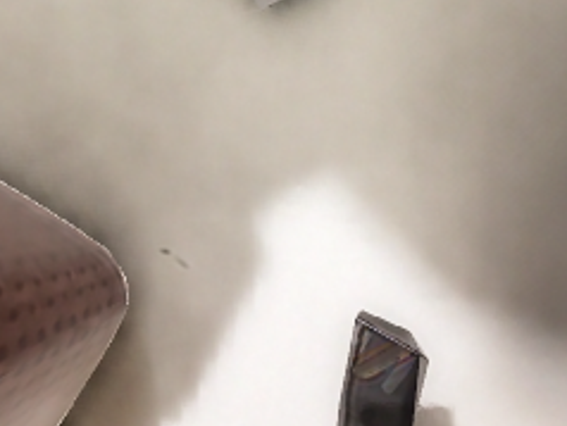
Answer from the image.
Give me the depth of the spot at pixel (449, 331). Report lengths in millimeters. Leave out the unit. 124
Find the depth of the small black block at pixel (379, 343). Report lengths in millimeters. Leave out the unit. 120
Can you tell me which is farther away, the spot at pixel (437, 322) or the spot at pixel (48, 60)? spot at pixel (48, 60)
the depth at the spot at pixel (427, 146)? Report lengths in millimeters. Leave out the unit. 123
